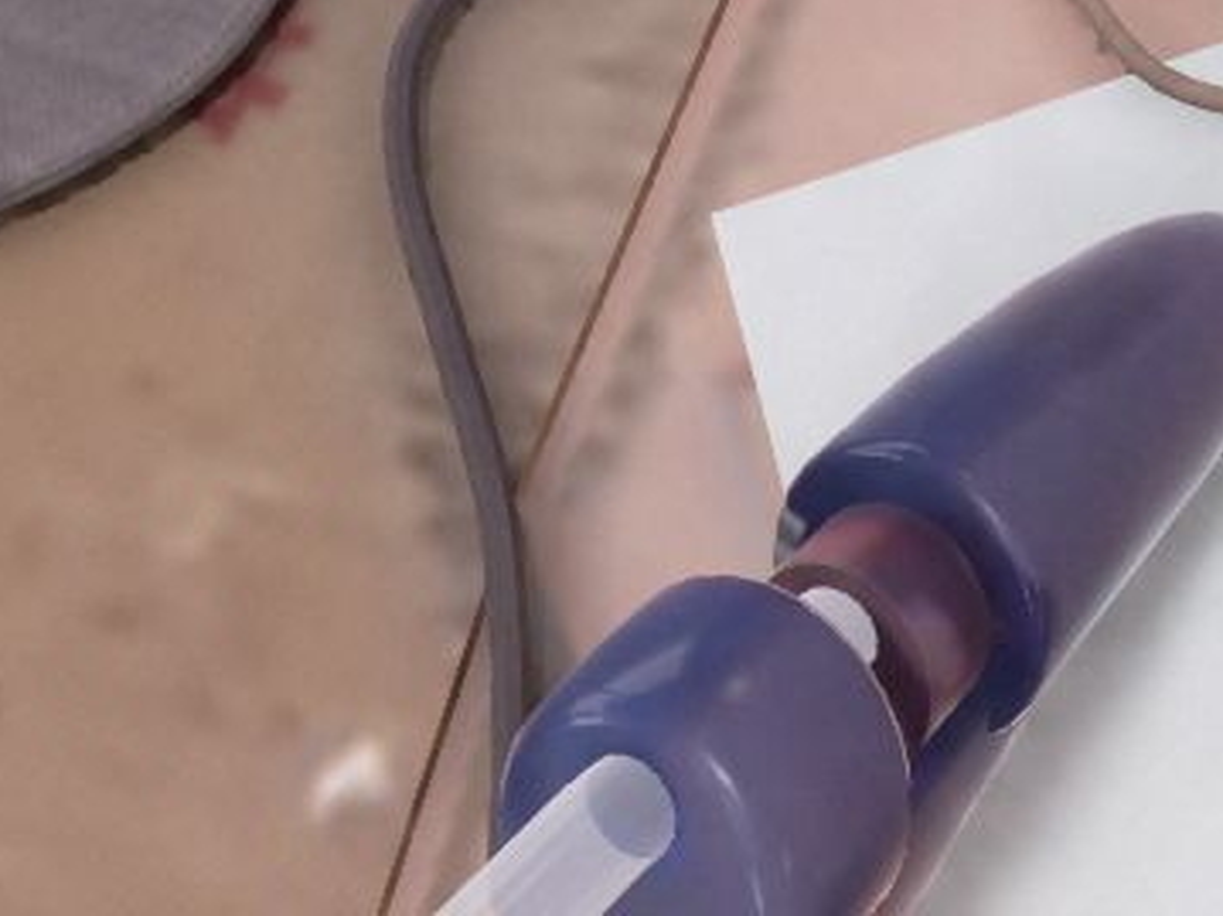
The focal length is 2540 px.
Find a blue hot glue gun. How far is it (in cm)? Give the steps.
Position in the image: (931, 556)
Edges: (790, 484), (1016, 735)
Span in pixels = sqrt((1016 - 790)**2 + (735 - 484)**2) = 338 px
True span ~ 2.7 cm
Distance = focal length * true span / span in pixels = 2540 * 2.7 / 338 = 20.3 cm
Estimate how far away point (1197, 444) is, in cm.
22.3
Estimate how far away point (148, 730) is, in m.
0.263
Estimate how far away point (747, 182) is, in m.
0.296
